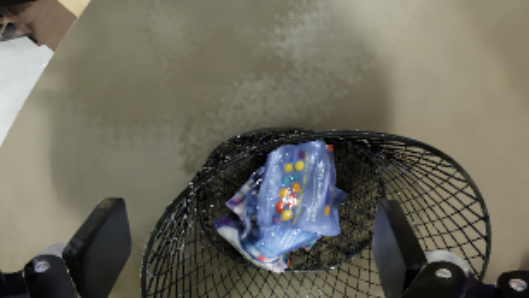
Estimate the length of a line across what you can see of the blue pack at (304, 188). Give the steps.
Physical size ≈ 5.1 cm
Edge pixels: (260, 188), (334, 188)
Size in the image = 334 - 260 = 74 px
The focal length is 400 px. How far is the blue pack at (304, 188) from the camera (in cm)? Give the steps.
Distance = focal length * physical size / size in the image = 400 * 5.1 / 74 = 27.6 cm
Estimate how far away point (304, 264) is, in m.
0.327
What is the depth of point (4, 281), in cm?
8.4
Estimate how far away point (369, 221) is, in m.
0.321
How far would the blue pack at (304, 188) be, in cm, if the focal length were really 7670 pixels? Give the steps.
Distance = focal length * physical size / size in the image = 7670 * 5.1 / 74 = 528.6 cm
